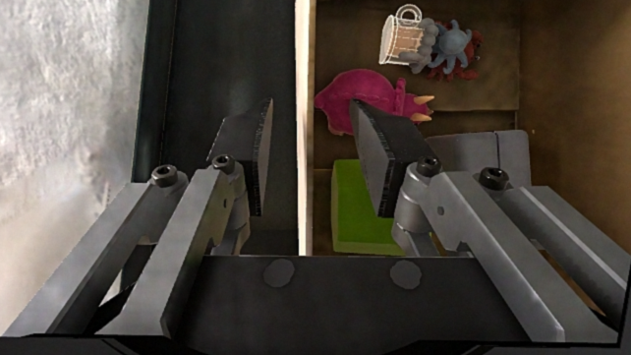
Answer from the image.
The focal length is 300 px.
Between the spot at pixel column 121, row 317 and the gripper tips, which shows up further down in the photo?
The spot at pixel column 121, row 317.

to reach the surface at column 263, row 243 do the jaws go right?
No.

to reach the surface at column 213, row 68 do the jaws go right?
No.

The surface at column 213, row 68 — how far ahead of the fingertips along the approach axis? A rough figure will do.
About 3 inches.

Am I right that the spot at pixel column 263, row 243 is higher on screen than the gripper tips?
No.

